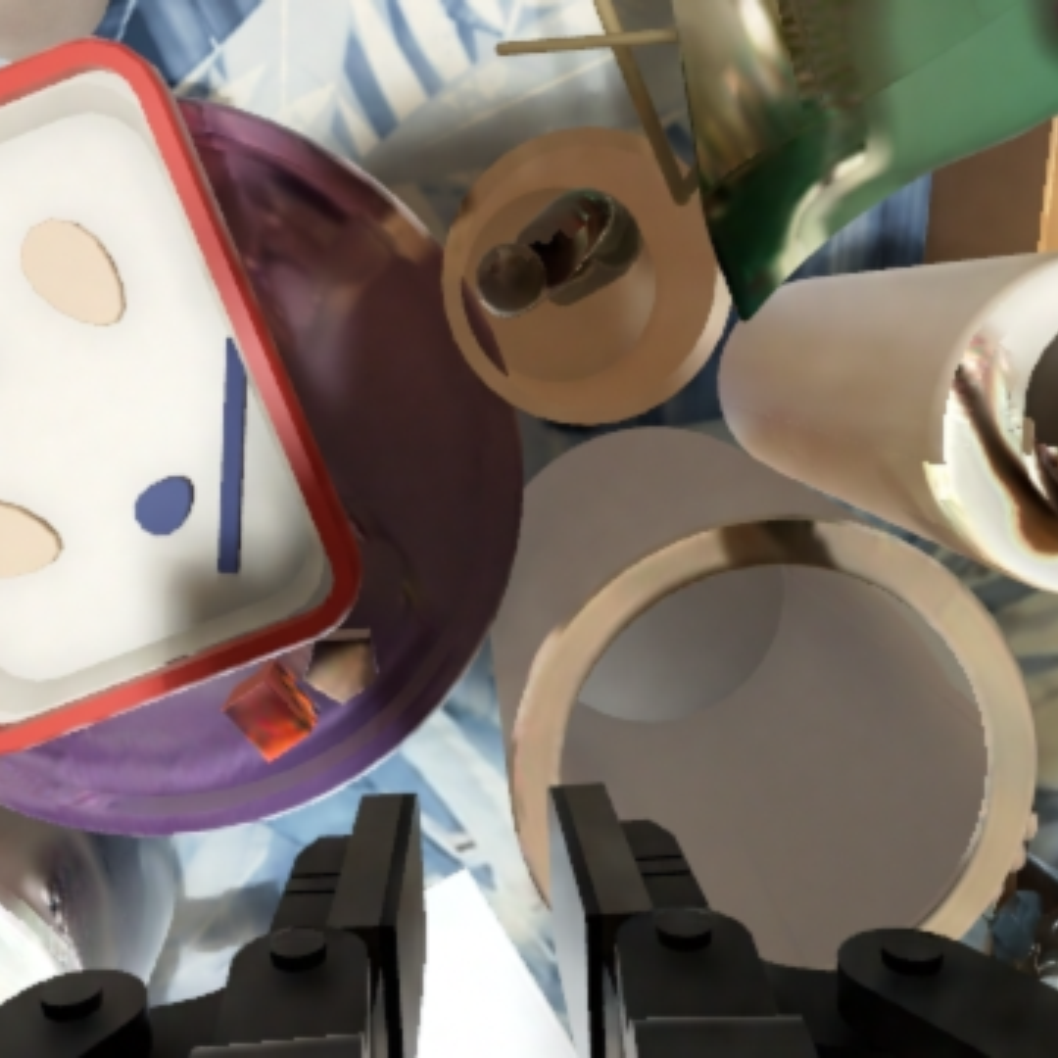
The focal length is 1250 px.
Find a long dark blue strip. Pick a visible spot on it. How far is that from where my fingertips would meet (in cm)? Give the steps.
Where the fingertips would meet: at (487, 887), depth ~ 14.8 cm
Long dark blue strip: at (230, 562), depth ~ 27.7 cm
Ahead = object depth - fingertip depth = 27.7 - 14.8 = 12.9 cm
Right of the fingertips ~ -5.6 cm
Down from the fingertips ~ -3.5 cm
Total distance = sqrt(ahead**2 + right**2 + down**2) = sqrt(12.9**2 + (-5.6)**2 + (-3.5)**2) = 14.5 cm
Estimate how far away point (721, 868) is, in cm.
28.6
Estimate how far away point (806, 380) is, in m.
0.276
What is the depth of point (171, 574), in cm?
28.1
